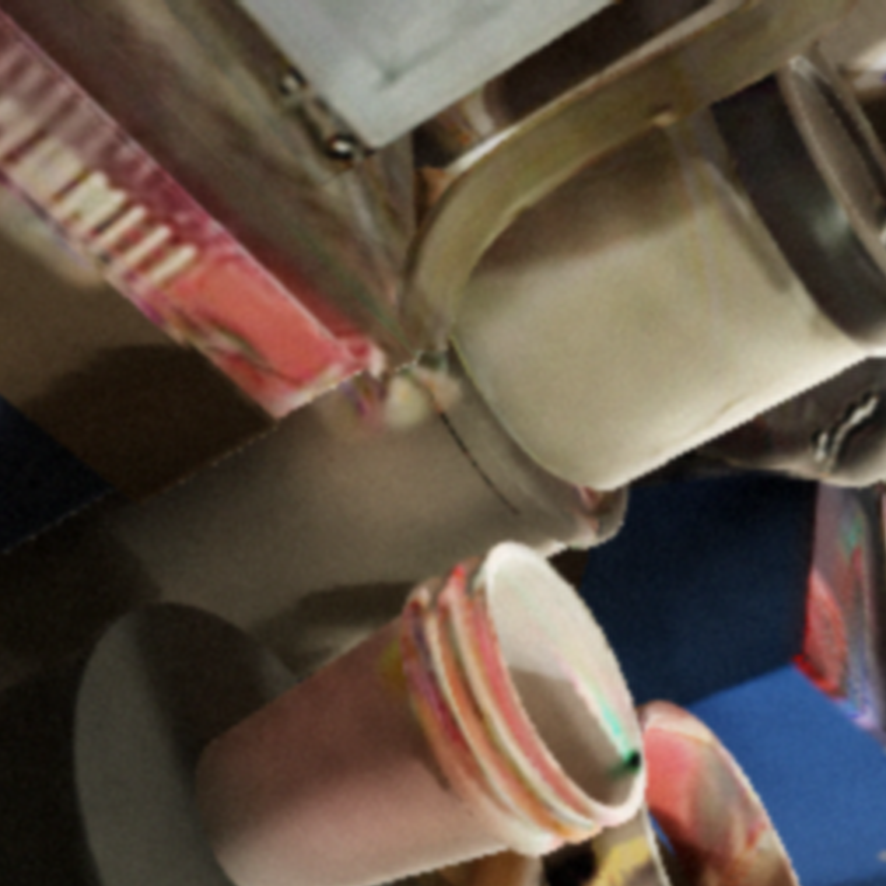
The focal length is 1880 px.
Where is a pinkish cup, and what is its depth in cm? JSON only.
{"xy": [481, 656], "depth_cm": 28.4}
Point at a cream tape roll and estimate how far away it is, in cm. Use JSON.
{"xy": [737, 877], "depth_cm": 40.7}
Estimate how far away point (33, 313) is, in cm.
31.5
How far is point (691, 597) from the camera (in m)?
0.440
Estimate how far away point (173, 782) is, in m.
0.316
